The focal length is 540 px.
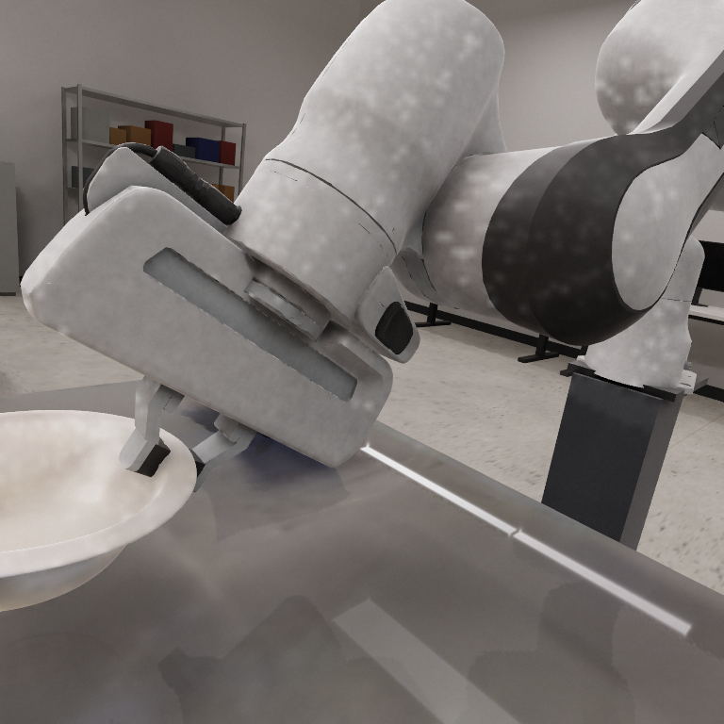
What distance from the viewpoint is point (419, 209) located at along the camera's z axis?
0.301m

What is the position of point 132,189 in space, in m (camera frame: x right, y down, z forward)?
(-0.095, -0.071, 0.225)

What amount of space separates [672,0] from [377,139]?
27.2 cm

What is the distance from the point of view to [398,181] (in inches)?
10.69

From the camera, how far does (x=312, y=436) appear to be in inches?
12.48

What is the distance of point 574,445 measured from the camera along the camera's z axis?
0.926 metres

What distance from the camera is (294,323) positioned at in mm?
272

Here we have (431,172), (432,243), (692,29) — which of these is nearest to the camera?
(431,172)

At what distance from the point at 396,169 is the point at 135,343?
0.488 ft

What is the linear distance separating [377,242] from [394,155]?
0.043 metres

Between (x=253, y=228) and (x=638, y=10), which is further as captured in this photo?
(x=638, y=10)

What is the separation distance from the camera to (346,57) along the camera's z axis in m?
0.272

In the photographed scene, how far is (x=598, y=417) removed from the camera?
0.893 metres

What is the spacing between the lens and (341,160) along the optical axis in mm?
260

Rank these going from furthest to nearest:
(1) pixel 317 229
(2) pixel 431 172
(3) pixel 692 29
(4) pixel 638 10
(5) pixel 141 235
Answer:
(4) pixel 638 10, (3) pixel 692 29, (2) pixel 431 172, (1) pixel 317 229, (5) pixel 141 235

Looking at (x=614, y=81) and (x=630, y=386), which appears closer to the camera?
(x=614, y=81)

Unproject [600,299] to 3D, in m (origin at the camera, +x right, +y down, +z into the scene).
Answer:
(0.108, -0.028, 0.247)

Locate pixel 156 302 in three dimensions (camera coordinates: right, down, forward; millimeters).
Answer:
(-91, -26, 240)

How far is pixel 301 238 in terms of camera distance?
0.254 metres

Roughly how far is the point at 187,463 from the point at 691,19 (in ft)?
1.343

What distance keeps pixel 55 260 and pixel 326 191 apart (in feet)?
0.391

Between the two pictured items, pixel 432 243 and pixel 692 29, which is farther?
pixel 692 29

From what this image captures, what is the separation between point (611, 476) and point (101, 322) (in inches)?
33.96
